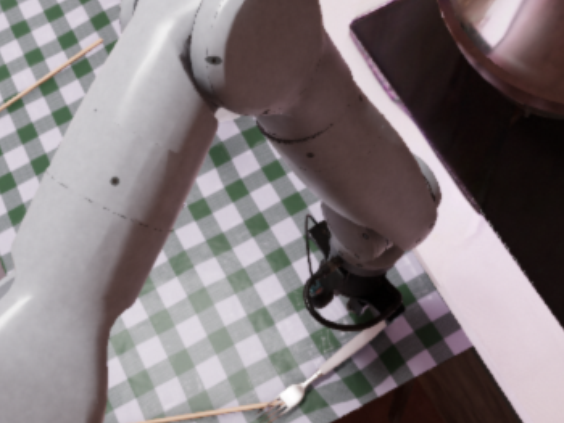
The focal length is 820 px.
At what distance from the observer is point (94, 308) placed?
511 mm

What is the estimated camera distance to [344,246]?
0.808 metres

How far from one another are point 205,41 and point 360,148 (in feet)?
0.664

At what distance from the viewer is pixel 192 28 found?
0.498 meters

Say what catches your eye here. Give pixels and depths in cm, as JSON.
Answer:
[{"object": "fork", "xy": [295, 390], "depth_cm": 101.9}]

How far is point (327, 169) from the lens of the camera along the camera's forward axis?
2.147ft

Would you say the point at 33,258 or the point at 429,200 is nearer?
the point at 33,258

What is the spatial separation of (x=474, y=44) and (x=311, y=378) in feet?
1.458

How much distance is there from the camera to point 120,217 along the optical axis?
50.2 cm

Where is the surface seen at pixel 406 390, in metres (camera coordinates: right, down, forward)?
(0.207, 0.297, 1.370)

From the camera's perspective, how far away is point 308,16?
528 millimetres

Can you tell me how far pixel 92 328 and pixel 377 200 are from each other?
285 mm

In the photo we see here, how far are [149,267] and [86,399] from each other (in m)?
0.094

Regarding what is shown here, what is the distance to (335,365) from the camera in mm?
1025

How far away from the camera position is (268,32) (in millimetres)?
506

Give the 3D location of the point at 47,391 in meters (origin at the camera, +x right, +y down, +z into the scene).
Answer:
(-0.145, 0.111, 0.495)

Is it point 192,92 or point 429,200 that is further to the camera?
point 429,200

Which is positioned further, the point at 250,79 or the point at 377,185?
the point at 377,185
